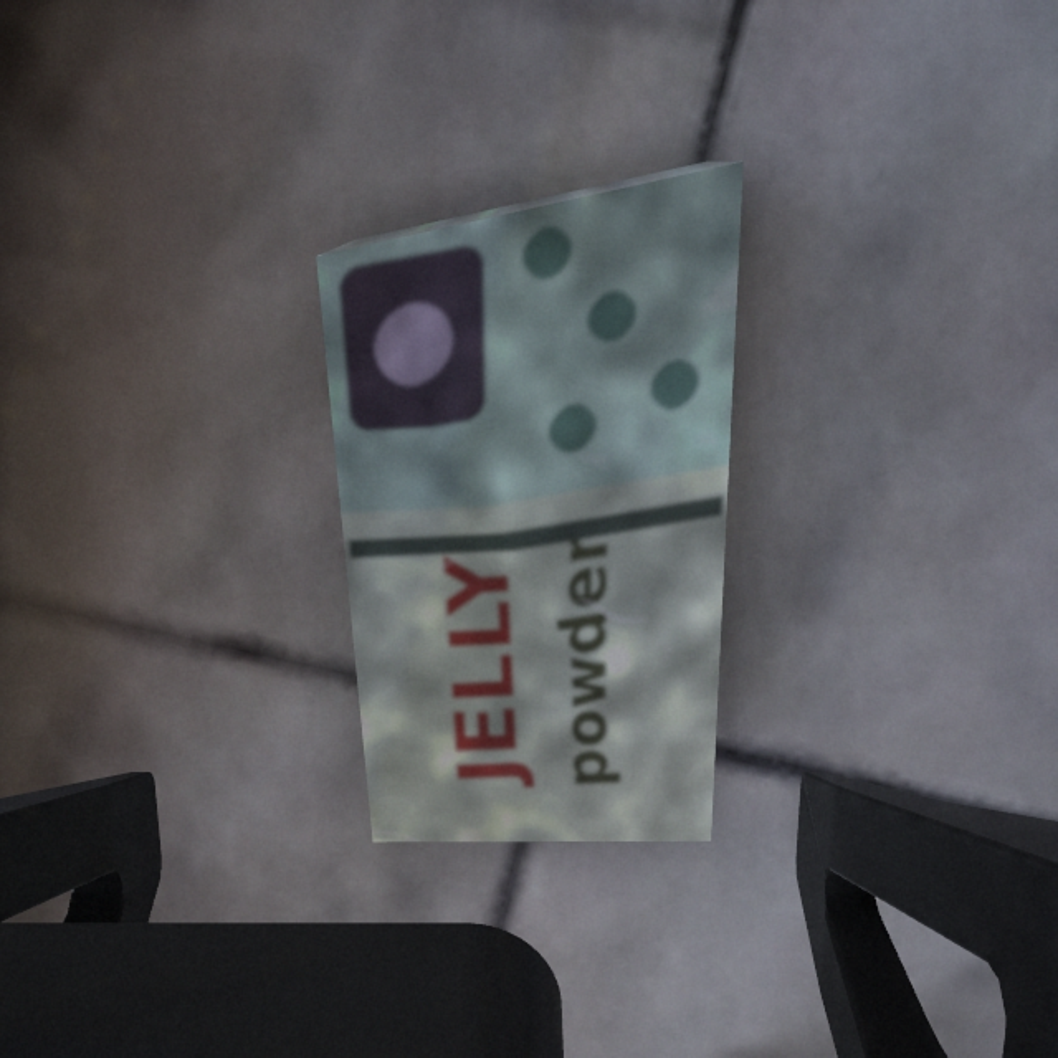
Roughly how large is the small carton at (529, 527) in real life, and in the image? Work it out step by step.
True size ≈ 10.7 cm
Edge pixels: (529, 200), (529, 841)
Size in the image = 841 - 200 = 641 px
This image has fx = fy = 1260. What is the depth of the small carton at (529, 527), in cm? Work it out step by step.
Depth = focal length * true size / size in the image = 1260 * 10.7 / 641 = 21.0 cm
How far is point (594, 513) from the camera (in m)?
0.20
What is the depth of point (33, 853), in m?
0.12
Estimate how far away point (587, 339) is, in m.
0.20
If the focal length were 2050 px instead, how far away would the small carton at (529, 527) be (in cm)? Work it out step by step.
Depth = focal length * true size / size in the image = 2050 * 10.7 / 641 = 34.2 cm
